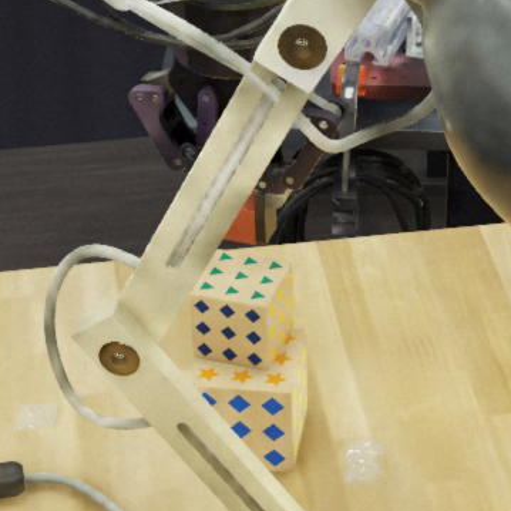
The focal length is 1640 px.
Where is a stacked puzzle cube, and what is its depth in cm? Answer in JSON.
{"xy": [228, 308], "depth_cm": 105.7}
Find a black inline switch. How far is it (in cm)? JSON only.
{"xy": [7, 478], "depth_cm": 107.7}
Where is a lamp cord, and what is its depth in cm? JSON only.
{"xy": [84, 487], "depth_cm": 107.5}
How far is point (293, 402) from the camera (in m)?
1.075
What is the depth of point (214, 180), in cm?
77.1
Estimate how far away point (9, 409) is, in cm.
116.1
